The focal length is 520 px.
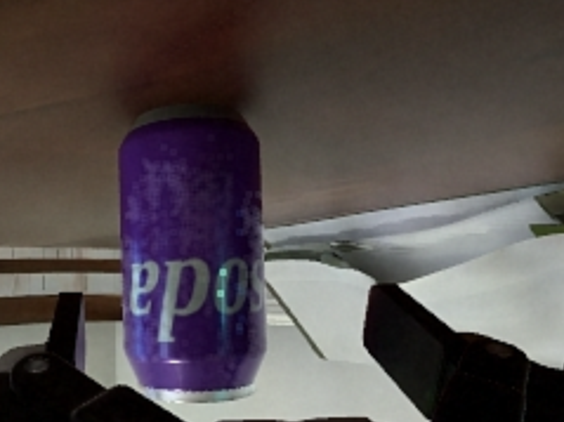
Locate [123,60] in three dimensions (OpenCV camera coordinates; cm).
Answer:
(-5.6, -5.2, 17.5)

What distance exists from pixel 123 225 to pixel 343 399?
94.2 cm

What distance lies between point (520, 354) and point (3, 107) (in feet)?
0.65

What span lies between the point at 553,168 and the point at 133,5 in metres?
0.39

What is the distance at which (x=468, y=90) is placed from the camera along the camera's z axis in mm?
253

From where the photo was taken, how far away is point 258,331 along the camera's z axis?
22.1 centimetres

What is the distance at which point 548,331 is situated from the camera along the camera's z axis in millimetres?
605

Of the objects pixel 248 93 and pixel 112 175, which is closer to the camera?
pixel 248 93

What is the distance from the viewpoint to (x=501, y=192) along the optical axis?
0.54 m

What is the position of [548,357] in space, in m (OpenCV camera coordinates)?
(0.263, 0.161, 0.649)

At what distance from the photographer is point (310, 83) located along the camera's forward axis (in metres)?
0.22

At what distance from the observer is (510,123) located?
31.5cm

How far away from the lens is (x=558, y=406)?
0.13m

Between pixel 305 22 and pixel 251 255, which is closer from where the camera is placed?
pixel 305 22

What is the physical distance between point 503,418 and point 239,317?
0.417 feet

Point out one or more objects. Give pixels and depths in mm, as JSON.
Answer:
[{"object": "purple can", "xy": [218, 229], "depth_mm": 212}]

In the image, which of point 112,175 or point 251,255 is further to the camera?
point 112,175

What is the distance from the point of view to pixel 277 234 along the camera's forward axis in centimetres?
74.0
